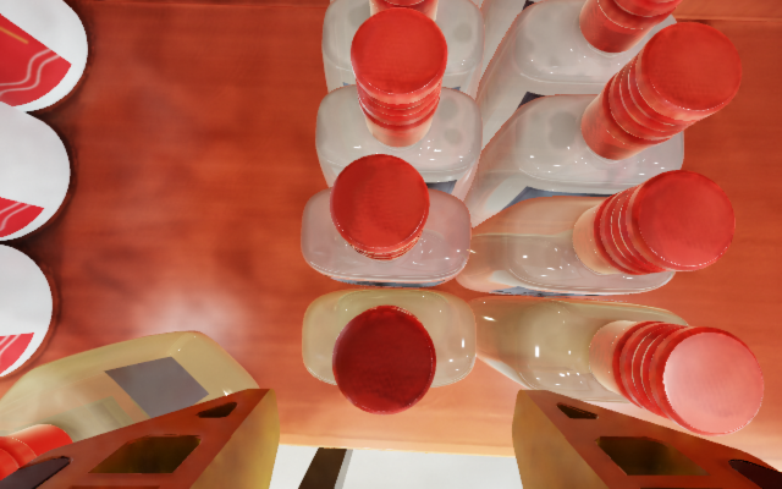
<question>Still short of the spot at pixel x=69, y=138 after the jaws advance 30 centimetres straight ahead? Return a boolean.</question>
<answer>false</answer>
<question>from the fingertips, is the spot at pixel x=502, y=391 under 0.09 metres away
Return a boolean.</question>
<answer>false</answer>
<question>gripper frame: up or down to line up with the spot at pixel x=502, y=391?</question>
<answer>down</answer>
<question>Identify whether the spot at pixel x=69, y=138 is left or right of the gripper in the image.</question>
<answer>left</answer>
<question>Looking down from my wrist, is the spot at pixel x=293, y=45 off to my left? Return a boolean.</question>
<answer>true</answer>
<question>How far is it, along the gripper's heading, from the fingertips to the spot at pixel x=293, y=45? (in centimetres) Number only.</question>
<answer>22.7</answer>
